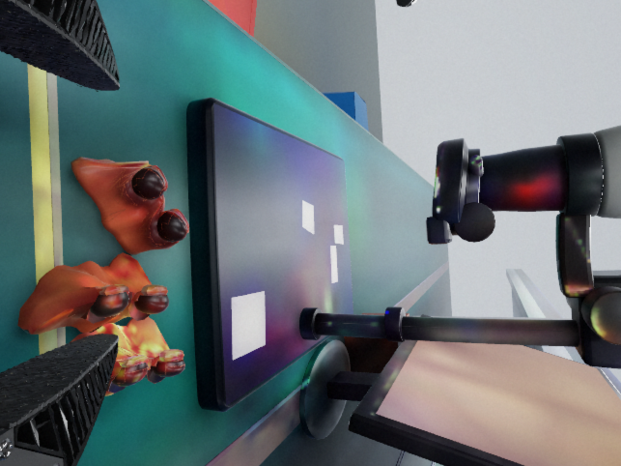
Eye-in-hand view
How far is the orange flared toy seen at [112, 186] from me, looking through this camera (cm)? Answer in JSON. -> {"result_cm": 27.3}
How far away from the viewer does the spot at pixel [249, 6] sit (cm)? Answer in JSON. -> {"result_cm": 106.7}
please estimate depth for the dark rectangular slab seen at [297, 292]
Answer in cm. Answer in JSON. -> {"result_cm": 52.1}
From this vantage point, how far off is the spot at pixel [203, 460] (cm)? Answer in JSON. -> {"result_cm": 37.3}
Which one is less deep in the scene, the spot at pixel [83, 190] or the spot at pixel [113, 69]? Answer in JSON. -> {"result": "spot at pixel [113, 69]"}
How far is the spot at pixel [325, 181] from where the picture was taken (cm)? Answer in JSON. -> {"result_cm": 63.6}
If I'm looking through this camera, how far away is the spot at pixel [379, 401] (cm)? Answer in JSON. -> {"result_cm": 42.8}
